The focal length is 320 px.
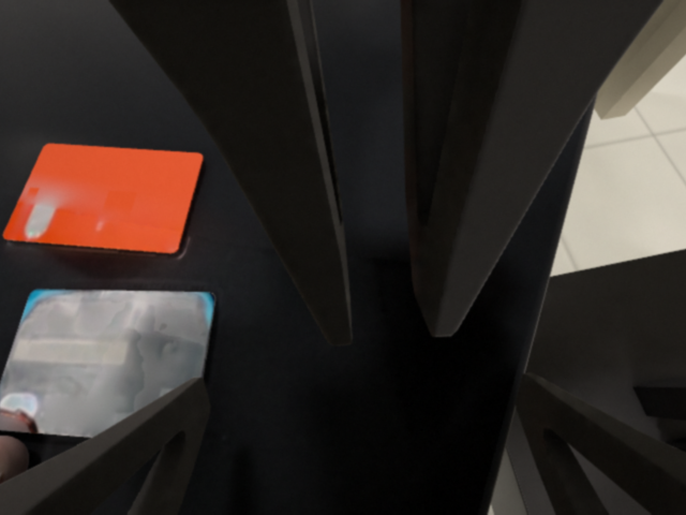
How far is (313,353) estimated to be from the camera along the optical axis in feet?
0.44

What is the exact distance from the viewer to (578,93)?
0.02 m

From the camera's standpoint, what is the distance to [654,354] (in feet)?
1.98

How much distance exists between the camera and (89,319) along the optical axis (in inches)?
5.50

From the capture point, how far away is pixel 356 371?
13.3cm

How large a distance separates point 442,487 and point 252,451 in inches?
2.82

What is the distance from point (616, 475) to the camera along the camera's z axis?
0.06m

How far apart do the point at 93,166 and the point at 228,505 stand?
16.7 centimetres

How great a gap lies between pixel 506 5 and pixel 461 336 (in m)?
0.13

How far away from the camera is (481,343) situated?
0.446 ft

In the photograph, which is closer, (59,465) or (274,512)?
(59,465)

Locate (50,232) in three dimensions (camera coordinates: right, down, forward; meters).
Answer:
(-0.137, -0.012, 0.157)

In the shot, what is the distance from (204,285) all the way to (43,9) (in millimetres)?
249

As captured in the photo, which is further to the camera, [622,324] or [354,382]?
[622,324]

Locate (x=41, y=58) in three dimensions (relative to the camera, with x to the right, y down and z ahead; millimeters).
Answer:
(-191, -126, 211)

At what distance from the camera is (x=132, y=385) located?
0.13m

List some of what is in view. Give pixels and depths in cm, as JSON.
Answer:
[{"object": "orange plastic card", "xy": [161, 197], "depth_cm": 16.0}]

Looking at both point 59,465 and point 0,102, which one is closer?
point 59,465
